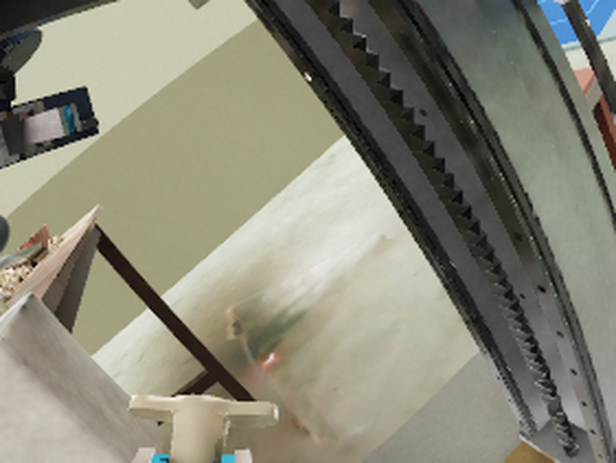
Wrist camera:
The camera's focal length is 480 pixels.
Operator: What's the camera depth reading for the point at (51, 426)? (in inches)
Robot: 6.9
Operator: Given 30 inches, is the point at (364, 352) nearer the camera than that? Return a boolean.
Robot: false
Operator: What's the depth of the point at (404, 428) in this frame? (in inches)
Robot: 25.3
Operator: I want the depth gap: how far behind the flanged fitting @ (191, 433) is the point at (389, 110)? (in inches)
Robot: 6.6
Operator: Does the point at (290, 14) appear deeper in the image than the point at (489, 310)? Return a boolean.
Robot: false
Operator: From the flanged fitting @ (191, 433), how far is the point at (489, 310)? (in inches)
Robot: 13.3
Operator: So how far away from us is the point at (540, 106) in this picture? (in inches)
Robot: 10.4
